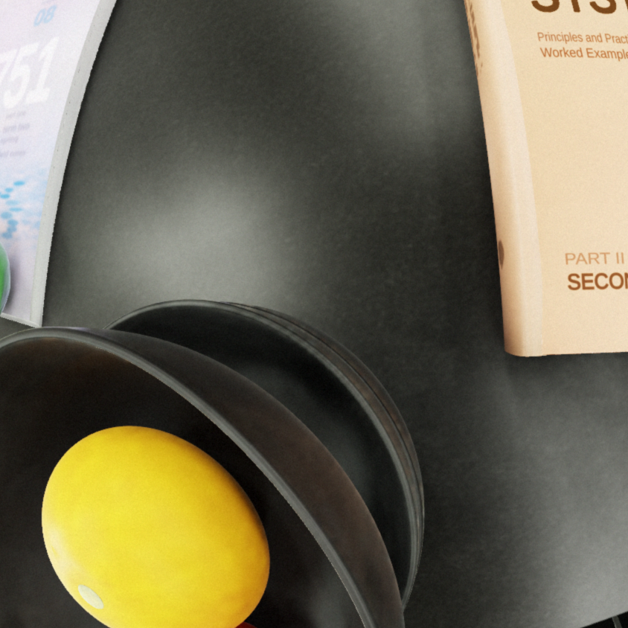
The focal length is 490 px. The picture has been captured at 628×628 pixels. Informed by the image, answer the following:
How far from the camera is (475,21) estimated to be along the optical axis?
0.185 m

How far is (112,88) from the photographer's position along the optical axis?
0.283 meters

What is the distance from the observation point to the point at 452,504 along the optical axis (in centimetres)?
22.2

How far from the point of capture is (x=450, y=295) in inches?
8.72

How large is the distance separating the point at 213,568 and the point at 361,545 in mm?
44

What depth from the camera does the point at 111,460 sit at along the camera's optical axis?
117 millimetres

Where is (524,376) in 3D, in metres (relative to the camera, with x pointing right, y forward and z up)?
(0.097, 0.211, -0.028)

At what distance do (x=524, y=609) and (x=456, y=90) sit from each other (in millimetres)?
272

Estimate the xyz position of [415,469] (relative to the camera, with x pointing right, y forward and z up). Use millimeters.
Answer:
(35, 164, -55)

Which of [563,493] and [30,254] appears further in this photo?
[30,254]

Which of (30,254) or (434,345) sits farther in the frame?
(30,254)

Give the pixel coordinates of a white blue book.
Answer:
(7, 132)

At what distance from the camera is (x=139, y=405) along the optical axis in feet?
0.534

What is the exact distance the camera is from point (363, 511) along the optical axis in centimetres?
10.5

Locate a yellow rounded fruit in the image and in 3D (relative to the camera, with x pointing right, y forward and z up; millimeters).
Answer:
[120, 491], at (-49, 111, -43)

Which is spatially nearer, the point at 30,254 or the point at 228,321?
the point at 228,321

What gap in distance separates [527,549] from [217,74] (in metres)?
0.309

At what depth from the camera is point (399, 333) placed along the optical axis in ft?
0.752

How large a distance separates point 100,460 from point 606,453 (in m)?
0.214
